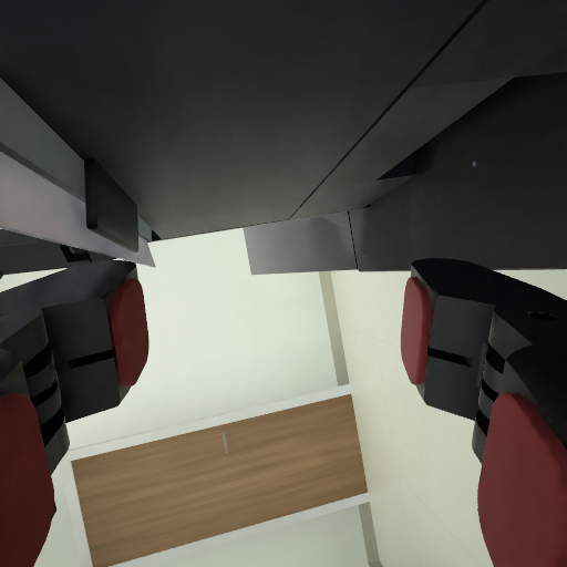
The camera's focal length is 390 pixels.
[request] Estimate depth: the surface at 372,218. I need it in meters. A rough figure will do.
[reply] ~0.34 meters
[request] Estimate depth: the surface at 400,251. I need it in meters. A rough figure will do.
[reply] ~0.30 meters
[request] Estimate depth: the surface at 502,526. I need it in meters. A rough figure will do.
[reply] ~0.07 meters
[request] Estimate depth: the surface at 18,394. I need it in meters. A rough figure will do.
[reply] ~0.07 meters
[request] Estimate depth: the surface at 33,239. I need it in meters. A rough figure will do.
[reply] ~0.39 meters
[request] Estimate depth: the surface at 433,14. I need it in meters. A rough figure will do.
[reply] ~0.09 meters
